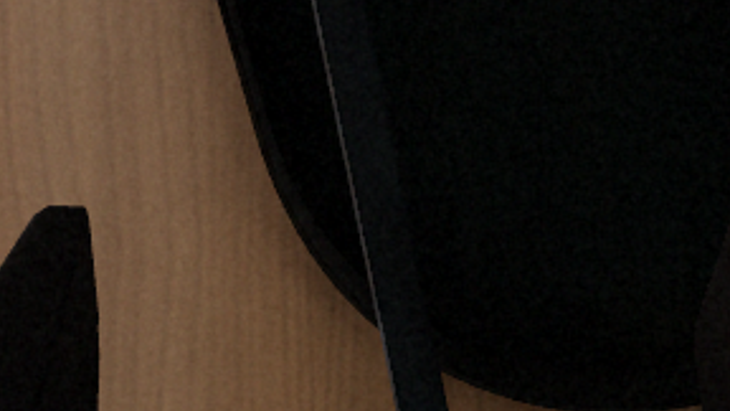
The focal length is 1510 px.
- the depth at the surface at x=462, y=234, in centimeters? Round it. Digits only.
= 33
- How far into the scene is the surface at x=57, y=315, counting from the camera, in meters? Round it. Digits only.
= 0.08
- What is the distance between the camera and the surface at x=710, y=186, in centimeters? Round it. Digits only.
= 34
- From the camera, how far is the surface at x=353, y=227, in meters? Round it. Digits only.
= 0.33
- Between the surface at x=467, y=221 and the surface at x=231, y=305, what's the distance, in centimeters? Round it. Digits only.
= 6
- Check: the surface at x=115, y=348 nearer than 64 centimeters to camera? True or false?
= true
